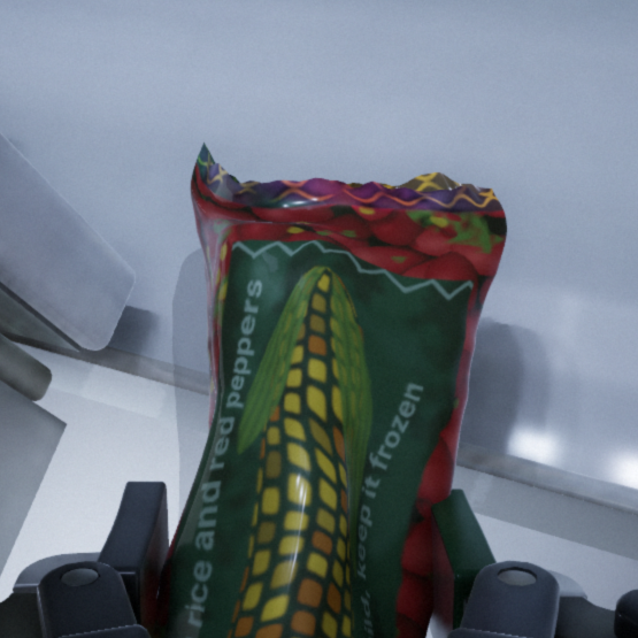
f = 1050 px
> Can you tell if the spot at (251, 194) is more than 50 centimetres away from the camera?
No
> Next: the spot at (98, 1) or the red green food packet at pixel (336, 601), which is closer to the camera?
red green food packet at pixel (336, 601)
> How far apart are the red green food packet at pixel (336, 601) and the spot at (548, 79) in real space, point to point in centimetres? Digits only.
17.5
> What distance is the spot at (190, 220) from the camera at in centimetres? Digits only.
29.9
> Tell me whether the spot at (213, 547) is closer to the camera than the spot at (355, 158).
Yes
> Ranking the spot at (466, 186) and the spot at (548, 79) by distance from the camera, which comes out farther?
spot at (548, 79)
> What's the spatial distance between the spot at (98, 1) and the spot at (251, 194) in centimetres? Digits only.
16.9
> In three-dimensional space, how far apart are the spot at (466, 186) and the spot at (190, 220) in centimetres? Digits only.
10.7
